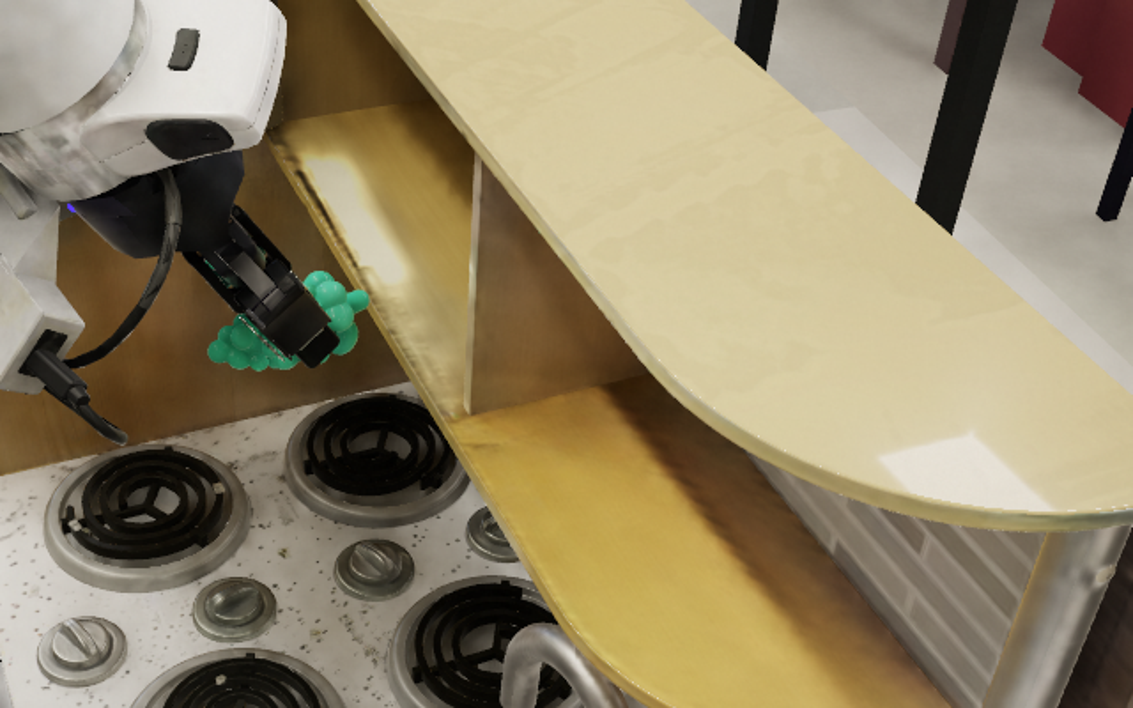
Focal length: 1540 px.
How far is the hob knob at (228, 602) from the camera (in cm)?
95.2
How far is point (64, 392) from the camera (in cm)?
59.0
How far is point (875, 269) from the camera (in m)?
0.600
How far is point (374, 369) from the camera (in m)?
1.160
